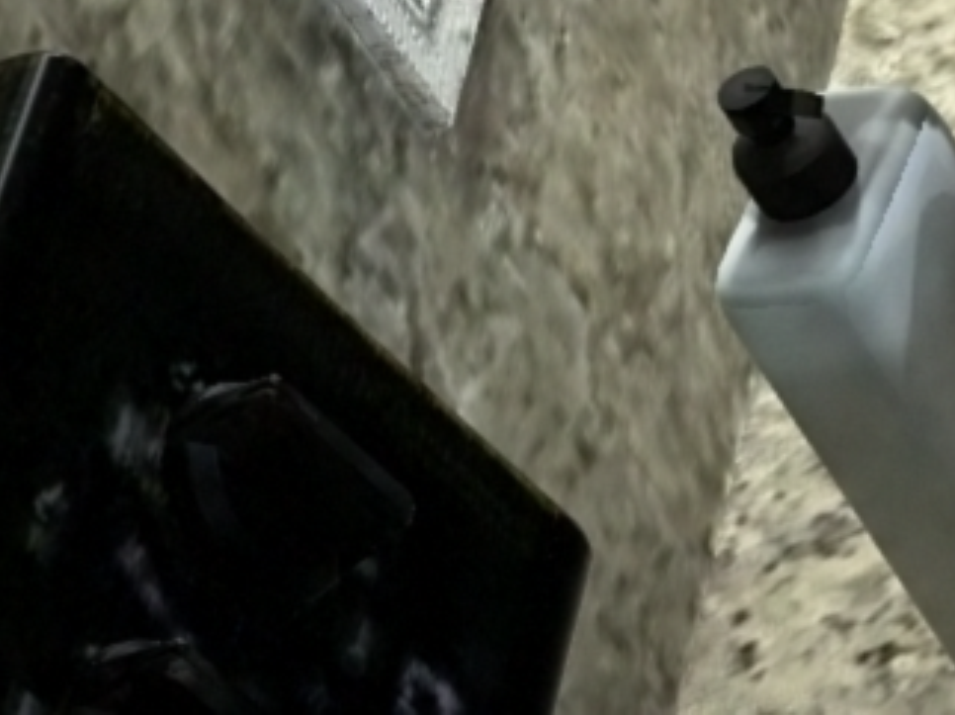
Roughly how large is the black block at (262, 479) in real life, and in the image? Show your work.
Actual span ≈ 4.5 cm
Edge pixels: (186, 403), (352, 569)
Apparent span = √((352 - 186)² + (569 - 403)²) = 235 px
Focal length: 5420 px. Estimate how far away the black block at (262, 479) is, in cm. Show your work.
Depth = focal length × actual span / apparent span = 5420 × 4.5 / 235 = 103.8 cm
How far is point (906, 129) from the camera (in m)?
1.180
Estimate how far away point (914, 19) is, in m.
1.545
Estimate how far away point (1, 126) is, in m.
1.010
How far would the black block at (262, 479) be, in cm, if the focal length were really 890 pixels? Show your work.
Depth = focal length × actual span / apparent span = 890 × 4.5 / 235 = 17.0 cm
